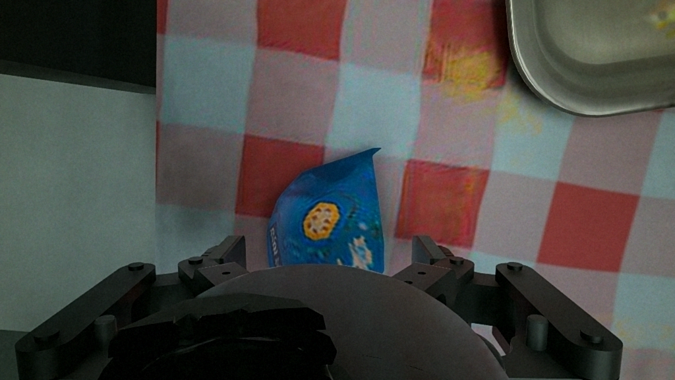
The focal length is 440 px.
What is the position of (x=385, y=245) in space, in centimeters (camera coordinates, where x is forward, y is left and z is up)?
(22.8, -2.5, -2.9)

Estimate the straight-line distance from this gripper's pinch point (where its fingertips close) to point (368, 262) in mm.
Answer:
20

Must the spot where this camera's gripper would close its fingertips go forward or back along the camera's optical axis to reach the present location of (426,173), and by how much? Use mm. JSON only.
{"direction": "forward", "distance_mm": 21}

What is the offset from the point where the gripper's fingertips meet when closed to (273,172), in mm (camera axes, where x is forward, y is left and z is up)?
(20, 29, 39)

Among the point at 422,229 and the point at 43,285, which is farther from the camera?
the point at 43,285

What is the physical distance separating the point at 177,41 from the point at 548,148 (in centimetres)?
19.2

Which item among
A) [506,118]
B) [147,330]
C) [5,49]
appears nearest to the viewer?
[147,330]

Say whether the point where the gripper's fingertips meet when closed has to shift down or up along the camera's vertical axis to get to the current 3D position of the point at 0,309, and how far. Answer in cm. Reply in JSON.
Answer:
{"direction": "down", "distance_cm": 19.4}

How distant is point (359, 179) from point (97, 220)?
737mm

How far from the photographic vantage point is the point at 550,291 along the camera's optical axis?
127 mm

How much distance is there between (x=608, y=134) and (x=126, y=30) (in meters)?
0.399

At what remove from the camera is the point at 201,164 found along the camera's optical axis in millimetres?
221

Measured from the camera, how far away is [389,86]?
0.707 ft

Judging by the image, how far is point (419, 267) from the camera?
13.3 centimetres

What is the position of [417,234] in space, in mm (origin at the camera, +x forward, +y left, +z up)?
(227, -42, -23)

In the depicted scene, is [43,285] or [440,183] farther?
[43,285]

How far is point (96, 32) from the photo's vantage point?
0.355 metres

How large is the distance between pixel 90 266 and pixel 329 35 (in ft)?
2.558

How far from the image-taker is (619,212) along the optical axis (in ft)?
0.742

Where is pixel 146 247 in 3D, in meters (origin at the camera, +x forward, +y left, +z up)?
(0.802, 0.352, -0.105)

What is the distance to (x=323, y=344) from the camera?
1.8 cm

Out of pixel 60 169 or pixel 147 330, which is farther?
pixel 60 169

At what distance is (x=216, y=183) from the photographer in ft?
0.730

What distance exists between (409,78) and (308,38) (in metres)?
0.053

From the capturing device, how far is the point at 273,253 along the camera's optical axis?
0.220 meters

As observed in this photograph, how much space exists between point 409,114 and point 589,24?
9.6 cm

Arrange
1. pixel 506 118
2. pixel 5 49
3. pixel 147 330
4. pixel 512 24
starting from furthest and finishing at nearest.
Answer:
pixel 5 49 > pixel 506 118 > pixel 512 24 > pixel 147 330
